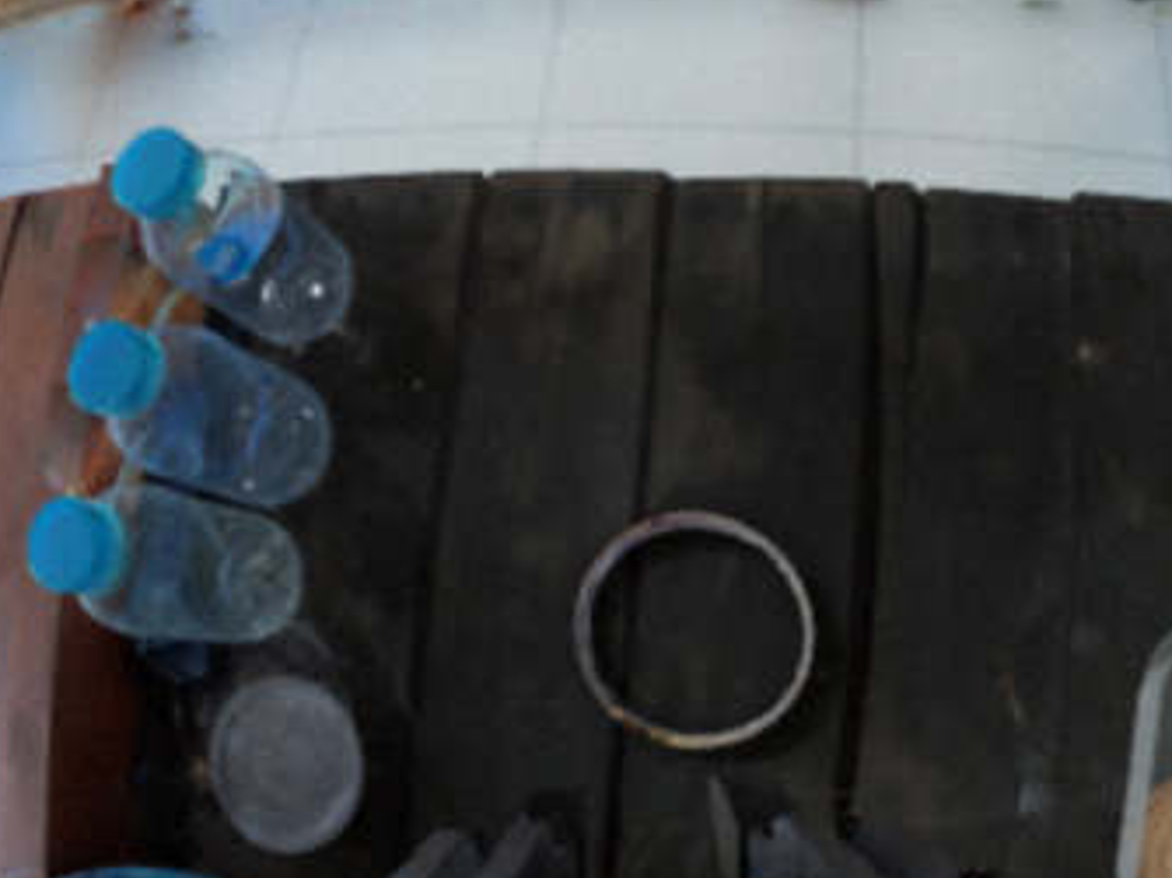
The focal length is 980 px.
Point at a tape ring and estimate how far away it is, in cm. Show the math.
Pixel: (722, 739)
Endpoints: (694, 515), (694, 747)
Size in pixels = 747 − 515 = 232 px
Physical size ≈ 8.2 cm
Distance = focal length × physical size ÷ size in pixels = 980 × 8.2 ÷ 232 = 34.6 cm
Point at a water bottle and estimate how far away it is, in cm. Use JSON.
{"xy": [169, 379], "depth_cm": 29.8}
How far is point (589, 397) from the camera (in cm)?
37.7
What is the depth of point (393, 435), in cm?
39.1
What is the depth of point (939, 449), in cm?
34.6
